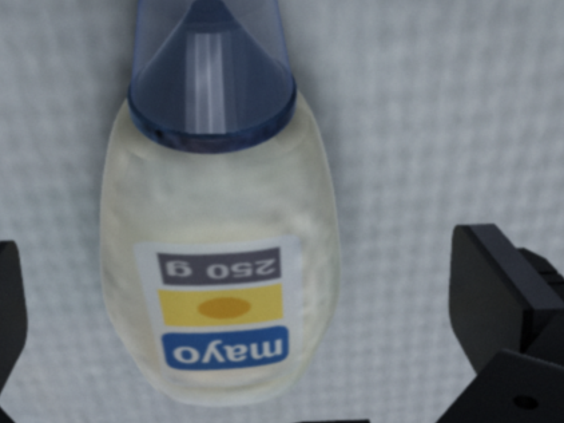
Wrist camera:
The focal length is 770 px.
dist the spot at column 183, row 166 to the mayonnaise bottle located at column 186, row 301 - 5.2 centimetres
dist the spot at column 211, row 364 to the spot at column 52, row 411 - 12.4 centimetres
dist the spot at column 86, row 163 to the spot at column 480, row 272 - 15.1 centimetres
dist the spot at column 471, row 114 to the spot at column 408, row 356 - 12.4 centimetres
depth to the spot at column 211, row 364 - 25.1 centimetres
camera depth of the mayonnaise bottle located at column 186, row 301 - 22.9 centimetres
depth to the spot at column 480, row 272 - 13.3 centimetres
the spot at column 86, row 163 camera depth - 24.6 centimetres
